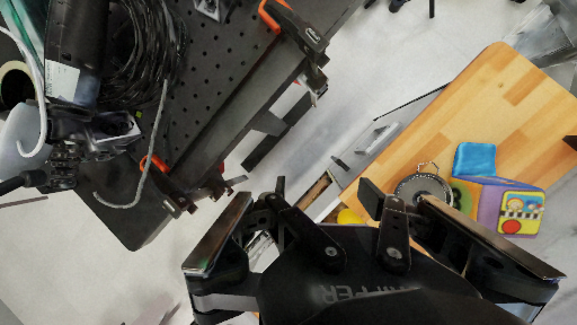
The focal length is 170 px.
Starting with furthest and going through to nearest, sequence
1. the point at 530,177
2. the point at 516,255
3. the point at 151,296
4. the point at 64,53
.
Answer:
the point at 151,296 → the point at 530,177 → the point at 64,53 → the point at 516,255

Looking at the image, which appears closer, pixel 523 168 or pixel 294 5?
pixel 294 5

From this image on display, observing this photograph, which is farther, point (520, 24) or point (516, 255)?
point (520, 24)

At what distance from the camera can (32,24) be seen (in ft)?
0.732

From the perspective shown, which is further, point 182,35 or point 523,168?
point 523,168

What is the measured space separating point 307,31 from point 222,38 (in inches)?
4.74

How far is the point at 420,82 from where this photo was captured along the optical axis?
834mm

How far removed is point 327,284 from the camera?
0.064 metres

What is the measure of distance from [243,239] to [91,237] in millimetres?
1783

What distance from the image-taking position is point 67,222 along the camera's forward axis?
1.222m

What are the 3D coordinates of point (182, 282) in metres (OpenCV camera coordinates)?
(-0.689, 0.777, 1.123)

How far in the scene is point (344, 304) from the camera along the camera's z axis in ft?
0.128

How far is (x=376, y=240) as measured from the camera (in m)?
0.084

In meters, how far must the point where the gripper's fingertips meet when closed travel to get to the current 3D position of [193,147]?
0.200

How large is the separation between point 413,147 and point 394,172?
5.8cm

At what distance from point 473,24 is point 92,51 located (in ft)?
4.305

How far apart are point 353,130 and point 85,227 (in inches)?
73.75

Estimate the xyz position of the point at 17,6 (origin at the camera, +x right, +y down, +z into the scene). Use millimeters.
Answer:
(-350, -201, 224)

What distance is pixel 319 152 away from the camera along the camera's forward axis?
930 millimetres

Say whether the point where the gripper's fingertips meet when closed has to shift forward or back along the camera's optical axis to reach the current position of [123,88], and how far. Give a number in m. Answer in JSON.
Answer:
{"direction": "forward", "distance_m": 0.041}

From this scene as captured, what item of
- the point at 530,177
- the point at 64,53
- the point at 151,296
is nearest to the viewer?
the point at 64,53

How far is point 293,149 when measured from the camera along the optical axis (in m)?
0.949

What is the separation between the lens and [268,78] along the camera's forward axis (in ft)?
0.776

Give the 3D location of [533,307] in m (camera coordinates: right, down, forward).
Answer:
(0.091, 0.054, 0.065)

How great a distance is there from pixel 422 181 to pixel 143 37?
1.508 ft

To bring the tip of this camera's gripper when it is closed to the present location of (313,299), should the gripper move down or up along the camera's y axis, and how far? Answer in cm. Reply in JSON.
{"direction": "down", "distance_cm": 2.8}

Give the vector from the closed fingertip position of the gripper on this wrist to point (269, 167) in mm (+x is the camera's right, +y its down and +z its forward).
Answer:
(-136, 10, 805)
